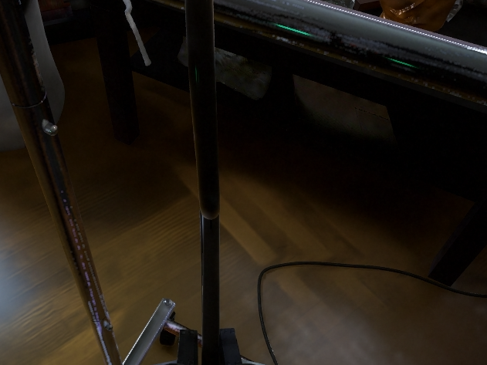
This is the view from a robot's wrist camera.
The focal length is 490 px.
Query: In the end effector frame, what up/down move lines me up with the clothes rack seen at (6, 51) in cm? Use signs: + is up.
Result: +14.2
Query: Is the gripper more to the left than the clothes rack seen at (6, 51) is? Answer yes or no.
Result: no
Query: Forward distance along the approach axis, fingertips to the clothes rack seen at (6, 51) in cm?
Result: 12.0
